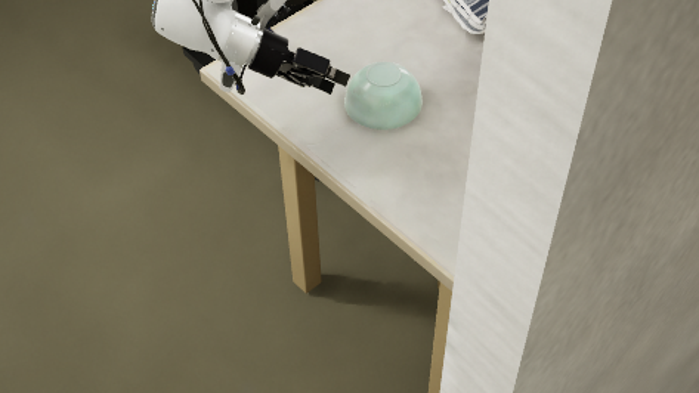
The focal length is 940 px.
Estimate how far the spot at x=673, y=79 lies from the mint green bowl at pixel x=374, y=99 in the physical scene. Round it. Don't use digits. ninety-seven centimetres
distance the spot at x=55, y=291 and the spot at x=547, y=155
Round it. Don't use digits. one hundred ninety-three centimetres
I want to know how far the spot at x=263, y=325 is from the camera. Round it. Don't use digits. two hundred thirty-eight centimetres
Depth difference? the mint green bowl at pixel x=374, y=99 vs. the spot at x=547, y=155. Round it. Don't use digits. ninety-five centimetres
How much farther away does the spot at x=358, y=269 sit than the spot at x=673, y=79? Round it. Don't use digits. one hundred sixty-eight centimetres
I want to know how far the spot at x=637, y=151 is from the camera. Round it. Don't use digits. eighty-six centimetres
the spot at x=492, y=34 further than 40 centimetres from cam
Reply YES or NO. YES
